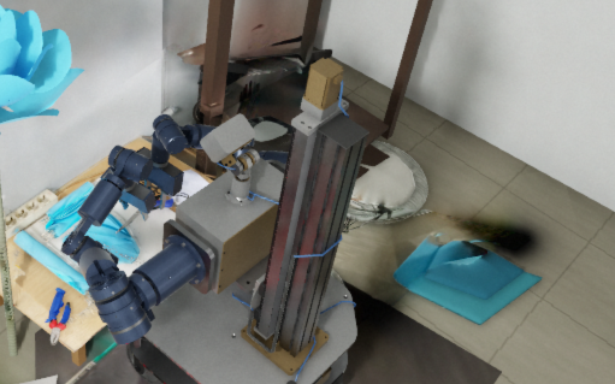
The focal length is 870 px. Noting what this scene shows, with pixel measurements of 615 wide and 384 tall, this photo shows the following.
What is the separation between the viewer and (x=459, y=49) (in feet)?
11.798

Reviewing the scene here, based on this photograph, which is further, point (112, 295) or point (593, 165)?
point (593, 165)

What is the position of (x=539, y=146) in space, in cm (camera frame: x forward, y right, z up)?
(361.9, 96.9, 19.1)

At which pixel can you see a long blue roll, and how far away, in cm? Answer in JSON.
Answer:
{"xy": [36, 253], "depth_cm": 262.6}

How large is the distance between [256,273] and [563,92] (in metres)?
1.713

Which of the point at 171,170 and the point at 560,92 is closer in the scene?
the point at 171,170

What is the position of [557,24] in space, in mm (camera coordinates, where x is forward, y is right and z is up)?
(3277, 946, 632)

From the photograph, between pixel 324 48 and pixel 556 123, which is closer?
pixel 556 123

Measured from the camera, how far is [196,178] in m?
2.990

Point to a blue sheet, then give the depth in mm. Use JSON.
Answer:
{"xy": [471, 265], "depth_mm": 3182}

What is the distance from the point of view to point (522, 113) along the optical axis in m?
3.581

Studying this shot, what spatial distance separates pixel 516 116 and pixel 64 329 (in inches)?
80.73

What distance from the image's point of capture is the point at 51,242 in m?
2.700

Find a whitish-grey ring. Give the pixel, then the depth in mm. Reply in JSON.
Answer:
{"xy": [411, 164], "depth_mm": 3543}

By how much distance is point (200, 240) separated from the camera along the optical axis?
7.055 feet

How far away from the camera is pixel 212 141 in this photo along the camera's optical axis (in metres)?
2.071

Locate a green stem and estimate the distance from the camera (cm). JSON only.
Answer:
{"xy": [6, 287], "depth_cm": 242.5}

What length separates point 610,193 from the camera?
3540mm

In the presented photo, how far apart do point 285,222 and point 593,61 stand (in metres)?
1.784

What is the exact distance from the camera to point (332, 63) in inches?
70.51

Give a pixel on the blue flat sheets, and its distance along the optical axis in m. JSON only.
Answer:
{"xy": [433, 290], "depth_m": 3.106}

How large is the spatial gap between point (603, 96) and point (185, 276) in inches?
77.42
